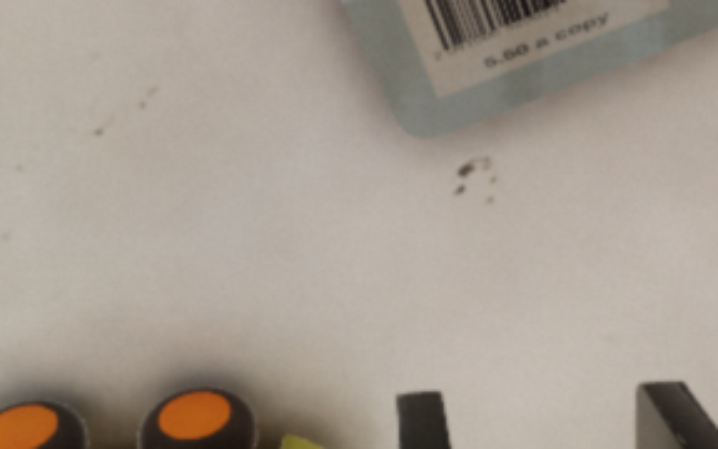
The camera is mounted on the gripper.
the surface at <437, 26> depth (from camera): 20.6 centimetres
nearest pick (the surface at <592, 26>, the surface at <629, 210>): the surface at <592, 26>
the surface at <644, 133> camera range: 23.7 centimetres
